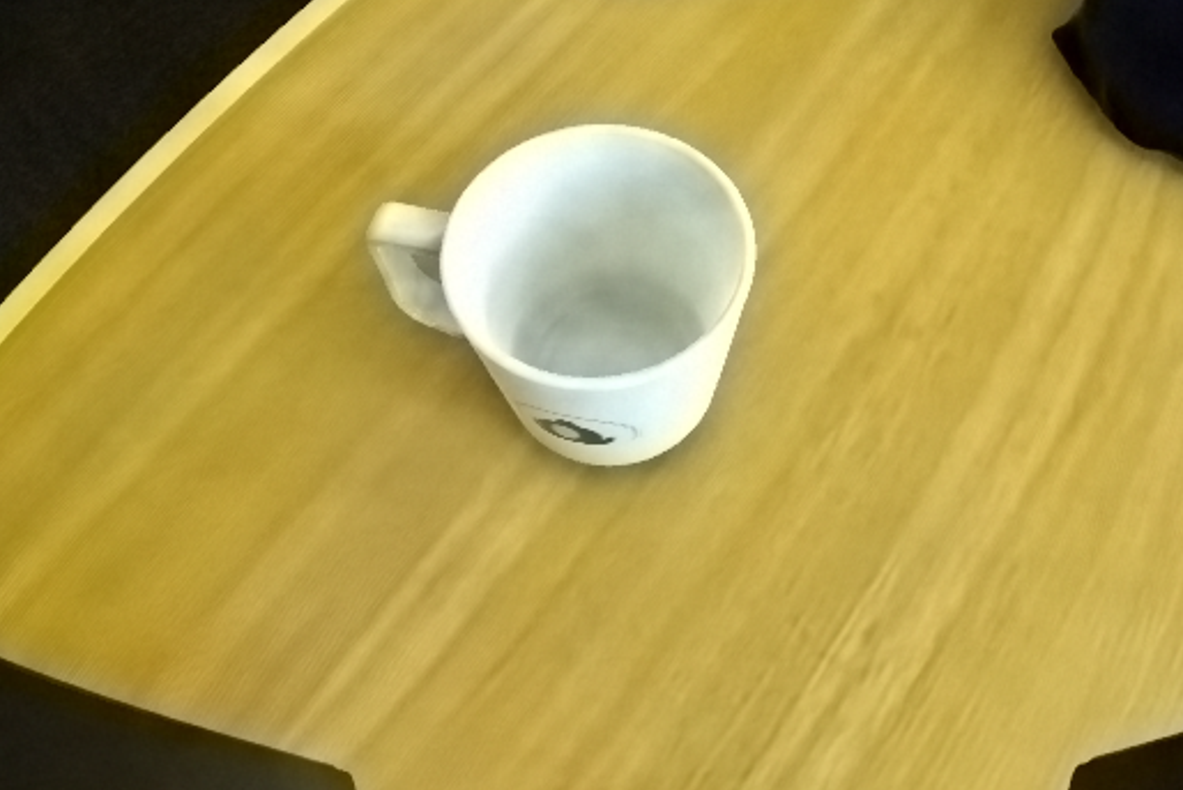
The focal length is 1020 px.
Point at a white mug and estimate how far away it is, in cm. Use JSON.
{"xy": [578, 256], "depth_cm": 37.6}
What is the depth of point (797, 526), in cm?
35.0
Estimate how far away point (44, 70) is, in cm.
148.1
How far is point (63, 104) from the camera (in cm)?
143.7
